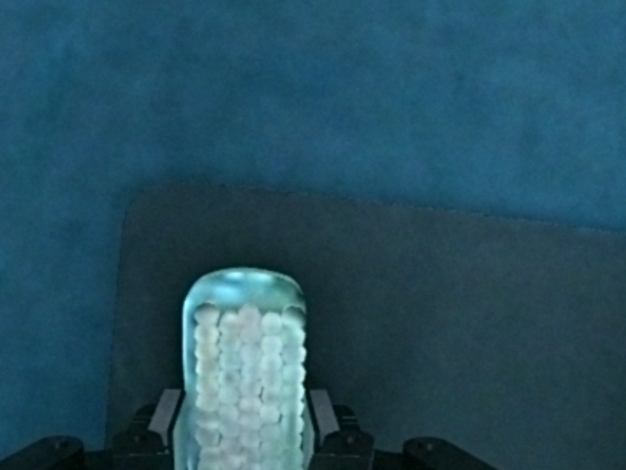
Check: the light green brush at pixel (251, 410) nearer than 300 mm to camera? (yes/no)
Yes
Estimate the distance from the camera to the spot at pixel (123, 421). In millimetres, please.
218 mm, roughly.
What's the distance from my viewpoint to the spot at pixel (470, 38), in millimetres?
Somewhere near 215 mm.
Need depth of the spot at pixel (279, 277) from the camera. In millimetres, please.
Close to 198 mm.
